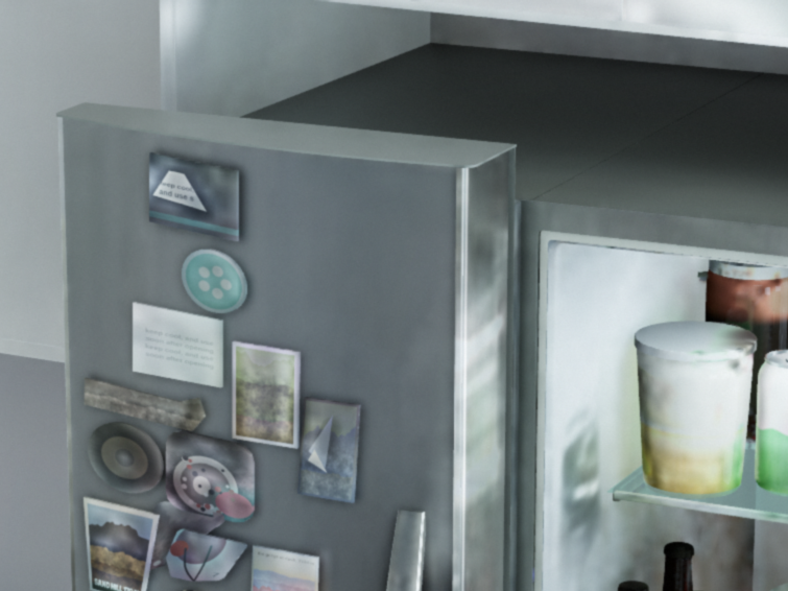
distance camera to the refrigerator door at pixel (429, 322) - 9 ft
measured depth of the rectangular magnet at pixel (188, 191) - 10 ft
